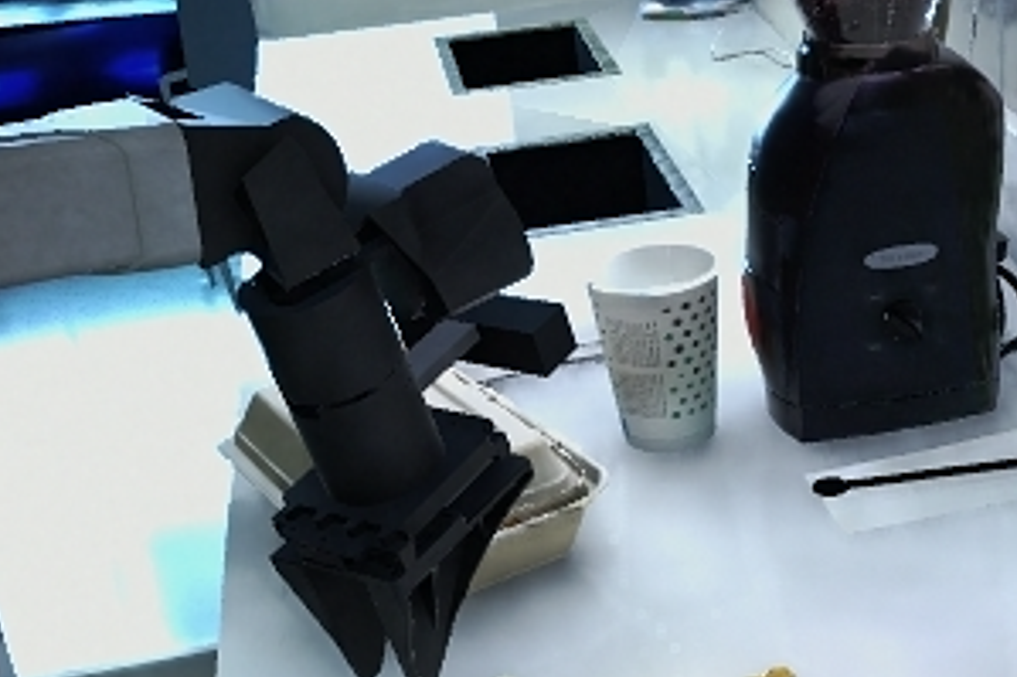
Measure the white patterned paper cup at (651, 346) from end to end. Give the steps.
Actual span ≈ 13.5 cm
Opposite edges: (651, 241), (651, 451)
Span in pixels = 451 - 241 = 210 px
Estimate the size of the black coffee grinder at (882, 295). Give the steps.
Actual span ≈ 24.1 cm
Opposite edges: (869, 45), (890, 431)
Span in pixels = sqrt((890 - 869)^2 + (431 - 45)^2) = 387 px
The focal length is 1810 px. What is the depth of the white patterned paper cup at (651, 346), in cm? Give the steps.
Depth = focal length * actual span / span in pixels = 1810 * 13.5 / 210 = 116.4 cm
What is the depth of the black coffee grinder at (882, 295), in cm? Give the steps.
Depth = focal length * actual span / span in pixels = 1810 * 24.1 / 387 = 112.7 cm
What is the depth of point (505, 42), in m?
2.19
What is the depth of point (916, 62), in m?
1.05
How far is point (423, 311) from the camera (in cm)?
80.2
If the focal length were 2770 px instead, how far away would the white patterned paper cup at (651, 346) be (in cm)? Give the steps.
Depth = focal length * actual span / span in pixels = 2770 * 13.5 / 210 = 178.1 cm
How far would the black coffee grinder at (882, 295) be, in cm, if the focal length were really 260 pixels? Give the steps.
Depth = focal length * actual span / span in pixels = 260 * 24.1 / 387 = 16.2 cm
